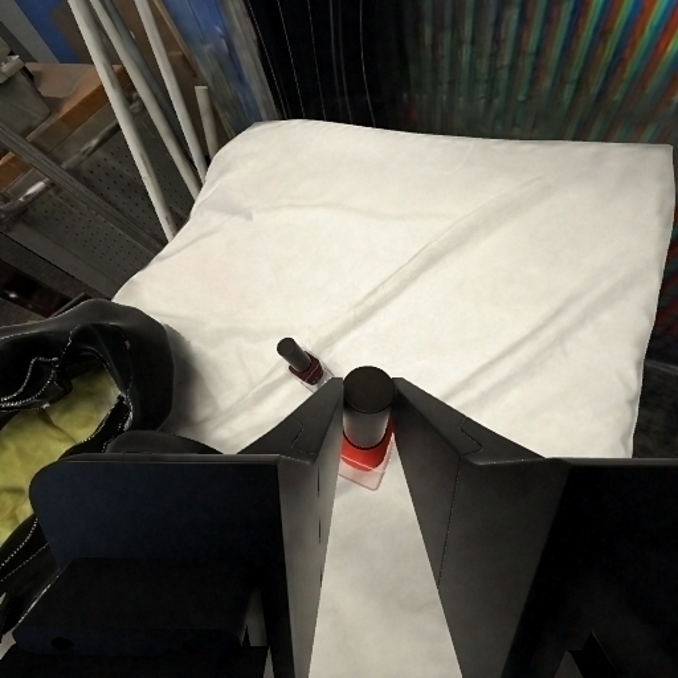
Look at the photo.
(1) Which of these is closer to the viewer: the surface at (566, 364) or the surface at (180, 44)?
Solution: the surface at (566, 364)
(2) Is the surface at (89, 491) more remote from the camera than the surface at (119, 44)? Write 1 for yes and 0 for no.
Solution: 0
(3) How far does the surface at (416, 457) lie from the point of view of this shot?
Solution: approx. 78 mm
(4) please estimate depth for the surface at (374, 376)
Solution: approx. 98 mm
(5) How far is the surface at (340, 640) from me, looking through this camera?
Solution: approx. 211 mm
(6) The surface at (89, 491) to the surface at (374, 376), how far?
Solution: approx. 75 mm
